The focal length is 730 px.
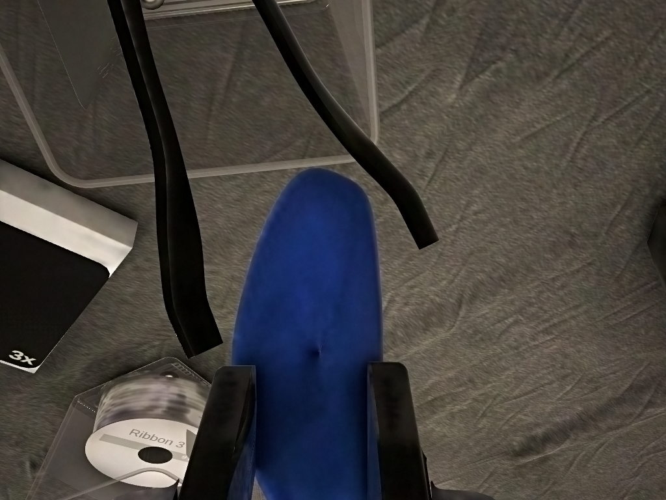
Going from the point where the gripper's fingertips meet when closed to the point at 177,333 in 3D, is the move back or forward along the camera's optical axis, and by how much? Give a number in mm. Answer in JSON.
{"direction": "forward", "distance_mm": 73}

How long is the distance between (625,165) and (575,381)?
0.570 ft

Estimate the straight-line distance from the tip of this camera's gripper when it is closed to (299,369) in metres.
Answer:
0.008

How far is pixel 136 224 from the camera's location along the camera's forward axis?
0.35 m

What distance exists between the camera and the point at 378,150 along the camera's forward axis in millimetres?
204

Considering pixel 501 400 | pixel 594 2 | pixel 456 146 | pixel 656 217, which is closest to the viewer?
pixel 594 2

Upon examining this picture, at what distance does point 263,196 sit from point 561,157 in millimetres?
139

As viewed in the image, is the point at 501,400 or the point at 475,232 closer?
the point at 475,232

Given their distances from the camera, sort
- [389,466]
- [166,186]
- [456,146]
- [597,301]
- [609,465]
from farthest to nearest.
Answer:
[609,465] > [597,301] > [456,146] > [166,186] > [389,466]

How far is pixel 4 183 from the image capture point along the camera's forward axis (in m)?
0.31

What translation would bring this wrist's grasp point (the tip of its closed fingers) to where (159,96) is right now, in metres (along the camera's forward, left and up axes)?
(0.090, 0.049, 0.075)

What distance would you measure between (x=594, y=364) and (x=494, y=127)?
200 mm

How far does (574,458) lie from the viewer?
0.54 m

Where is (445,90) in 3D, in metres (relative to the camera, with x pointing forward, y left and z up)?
(0.305, -0.047, 0.067)

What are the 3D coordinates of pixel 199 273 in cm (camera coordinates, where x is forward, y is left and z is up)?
(22.8, 4.2, -0.7)

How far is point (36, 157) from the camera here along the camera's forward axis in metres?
0.32

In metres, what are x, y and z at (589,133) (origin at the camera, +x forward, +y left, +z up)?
(0.323, -0.114, 0.051)

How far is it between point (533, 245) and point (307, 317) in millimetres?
268

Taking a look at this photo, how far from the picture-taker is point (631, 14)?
0.28m

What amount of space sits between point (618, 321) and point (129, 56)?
0.32m

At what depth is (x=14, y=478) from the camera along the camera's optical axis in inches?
20.55

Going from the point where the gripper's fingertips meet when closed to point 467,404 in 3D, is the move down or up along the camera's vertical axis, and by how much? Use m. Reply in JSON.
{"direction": "down", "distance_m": 0.073}

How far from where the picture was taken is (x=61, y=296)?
35.7 cm

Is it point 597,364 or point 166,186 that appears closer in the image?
point 166,186

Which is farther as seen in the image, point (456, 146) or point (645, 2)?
point (456, 146)

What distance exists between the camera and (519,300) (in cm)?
40.5

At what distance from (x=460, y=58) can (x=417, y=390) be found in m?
0.24
